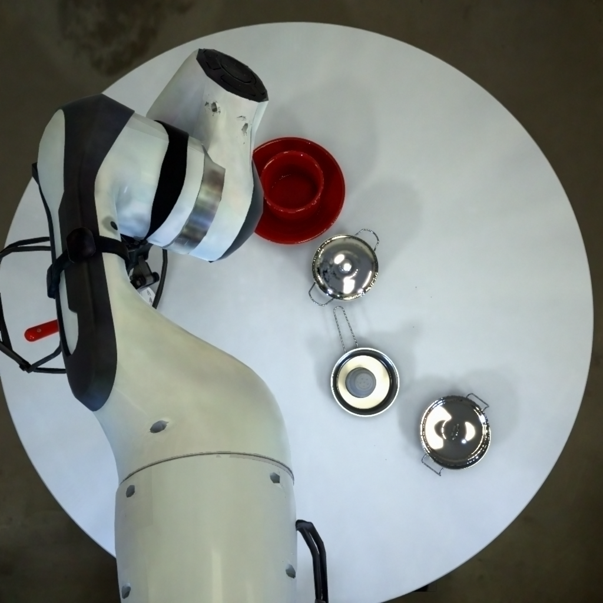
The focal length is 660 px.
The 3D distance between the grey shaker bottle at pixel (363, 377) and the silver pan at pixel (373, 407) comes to 87 millimeters.
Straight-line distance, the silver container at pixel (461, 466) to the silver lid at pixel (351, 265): 325 millimeters.
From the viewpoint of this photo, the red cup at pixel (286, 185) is 1025 millimeters away.
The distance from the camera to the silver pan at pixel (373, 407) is 982 millimeters.
